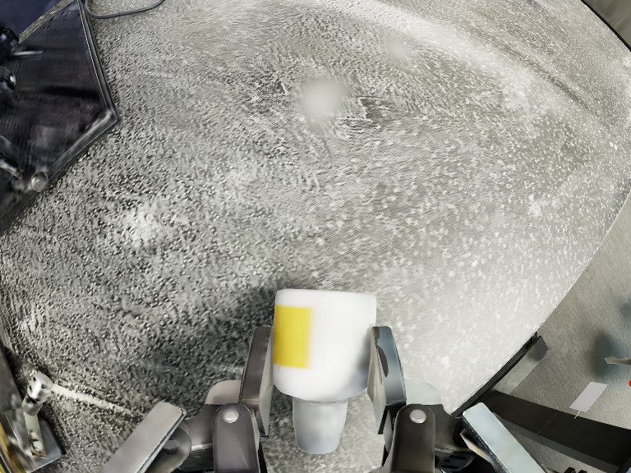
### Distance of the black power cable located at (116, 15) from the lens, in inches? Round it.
About 9 in.

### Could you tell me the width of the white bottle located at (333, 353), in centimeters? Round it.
Somewhere near 4 cm.

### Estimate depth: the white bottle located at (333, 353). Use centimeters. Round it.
11 cm or so.

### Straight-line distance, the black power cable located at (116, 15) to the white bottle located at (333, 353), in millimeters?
356 mm or so.

